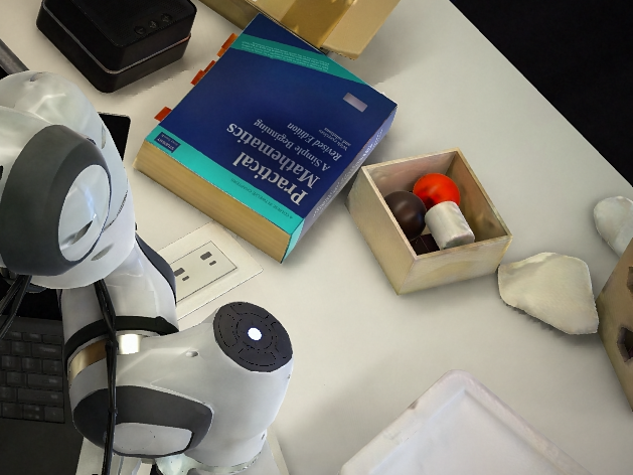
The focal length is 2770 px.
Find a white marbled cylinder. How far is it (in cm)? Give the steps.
Position in the image: (443, 213)
Endpoints: (432, 235), (464, 218)
Apparent size = √((464 - 432)² + (235 - 218)²) = 36 px
Actual size ≈ 3.6 cm
Depth = focal length × actual size / apparent size = 2770 × 3.6 / 36 = 277.0 cm
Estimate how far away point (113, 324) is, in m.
2.240
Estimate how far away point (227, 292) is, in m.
2.774
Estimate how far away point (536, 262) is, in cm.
288.7
